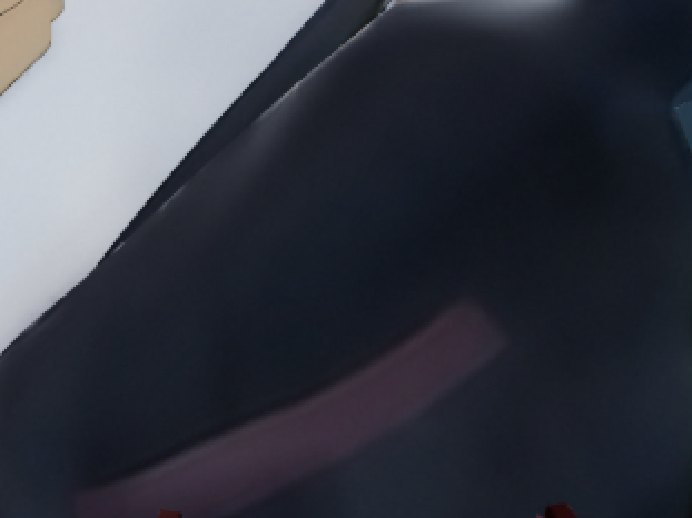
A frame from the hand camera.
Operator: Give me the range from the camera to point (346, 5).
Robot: 19.2cm
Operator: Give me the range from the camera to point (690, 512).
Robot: 13.9cm
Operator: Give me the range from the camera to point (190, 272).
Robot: 13.6cm
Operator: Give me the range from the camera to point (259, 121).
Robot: 17.1cm
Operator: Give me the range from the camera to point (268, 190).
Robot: 13.7cm
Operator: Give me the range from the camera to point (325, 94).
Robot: 14.2cm
